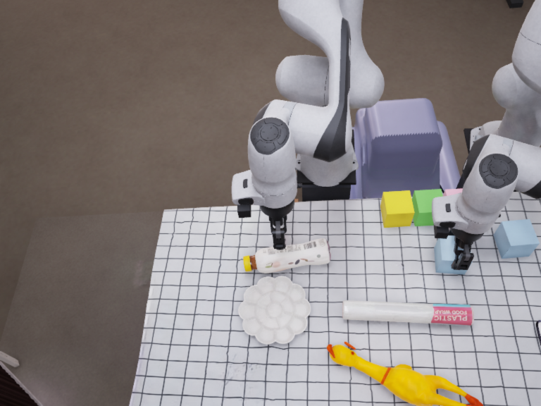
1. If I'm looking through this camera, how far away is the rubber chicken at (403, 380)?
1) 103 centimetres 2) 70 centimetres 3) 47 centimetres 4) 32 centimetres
1) 103 centimetres
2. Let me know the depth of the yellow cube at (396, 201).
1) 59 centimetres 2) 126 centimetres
2) 126 centimetres
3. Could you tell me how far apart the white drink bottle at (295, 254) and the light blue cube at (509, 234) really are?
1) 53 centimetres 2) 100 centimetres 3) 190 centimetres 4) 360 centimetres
1) 53 centimetres
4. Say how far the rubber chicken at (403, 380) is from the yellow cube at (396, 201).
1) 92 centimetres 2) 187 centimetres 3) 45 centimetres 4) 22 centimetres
3) 45 centimetres
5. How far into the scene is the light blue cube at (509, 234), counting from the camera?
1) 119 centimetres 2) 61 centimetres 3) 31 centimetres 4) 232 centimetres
1) 119 centimetres
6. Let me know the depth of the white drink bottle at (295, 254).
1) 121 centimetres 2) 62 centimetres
1) 121 centimetres
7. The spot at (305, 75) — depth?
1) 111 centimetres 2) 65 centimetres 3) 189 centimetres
1) 111 centimetres
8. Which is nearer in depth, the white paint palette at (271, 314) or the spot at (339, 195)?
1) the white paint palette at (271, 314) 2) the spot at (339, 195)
1) the white paint palette at (271, 314)
